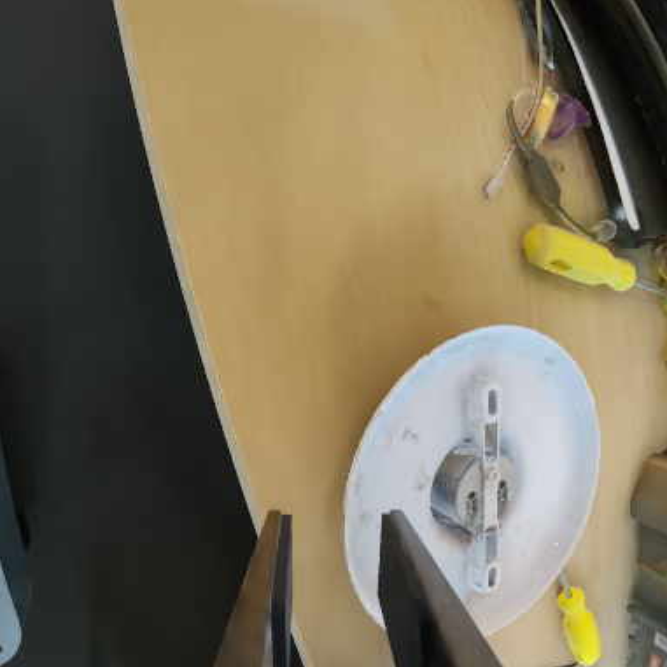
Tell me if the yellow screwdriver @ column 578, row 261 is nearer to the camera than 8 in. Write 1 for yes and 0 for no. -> 0
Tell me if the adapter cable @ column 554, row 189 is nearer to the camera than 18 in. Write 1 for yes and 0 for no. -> 1
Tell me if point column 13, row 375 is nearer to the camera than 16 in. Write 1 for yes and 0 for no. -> 0
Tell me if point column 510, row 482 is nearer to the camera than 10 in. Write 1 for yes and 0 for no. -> 1
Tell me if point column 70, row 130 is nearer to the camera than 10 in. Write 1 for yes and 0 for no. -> 0
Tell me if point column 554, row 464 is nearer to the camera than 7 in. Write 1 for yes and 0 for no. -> 0
